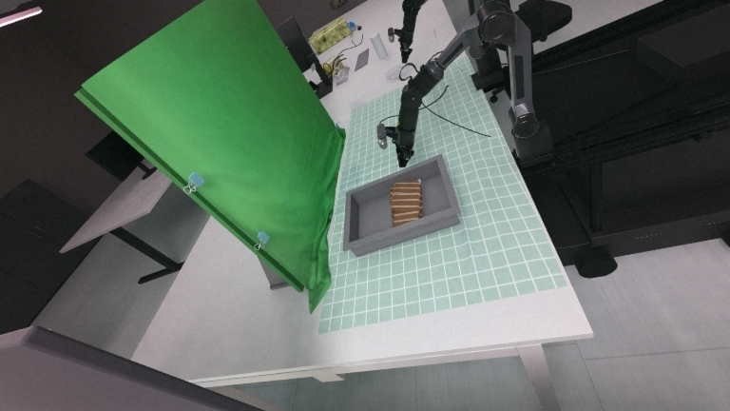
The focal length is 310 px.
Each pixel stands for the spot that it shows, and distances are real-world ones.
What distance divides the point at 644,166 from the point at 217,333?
1594 millimetres

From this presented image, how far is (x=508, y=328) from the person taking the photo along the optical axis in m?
0.670

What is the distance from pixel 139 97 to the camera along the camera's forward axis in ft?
2.205

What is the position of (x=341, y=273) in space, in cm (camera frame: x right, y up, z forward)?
(-7.5, -21.9, 100.2)

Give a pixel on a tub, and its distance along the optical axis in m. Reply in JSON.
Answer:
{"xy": [361, 217], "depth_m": 1.135}

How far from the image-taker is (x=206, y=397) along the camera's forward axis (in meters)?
0.425

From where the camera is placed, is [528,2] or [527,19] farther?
[527,19]

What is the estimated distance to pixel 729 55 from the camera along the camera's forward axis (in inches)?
33.39

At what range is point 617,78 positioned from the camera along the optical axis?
1.057 metres

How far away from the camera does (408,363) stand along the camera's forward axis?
0.773 metres

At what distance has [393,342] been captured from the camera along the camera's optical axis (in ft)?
2.528

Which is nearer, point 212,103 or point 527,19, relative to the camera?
point 212,103

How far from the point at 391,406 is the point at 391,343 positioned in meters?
0.815

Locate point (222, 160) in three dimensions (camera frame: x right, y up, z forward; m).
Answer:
(-0.383, 0.122, 0.838)

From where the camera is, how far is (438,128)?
1.285 meters

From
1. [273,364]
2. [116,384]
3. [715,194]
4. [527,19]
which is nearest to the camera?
[116,384]

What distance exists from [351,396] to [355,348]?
2.846 feet

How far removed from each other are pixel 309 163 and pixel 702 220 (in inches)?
57.13
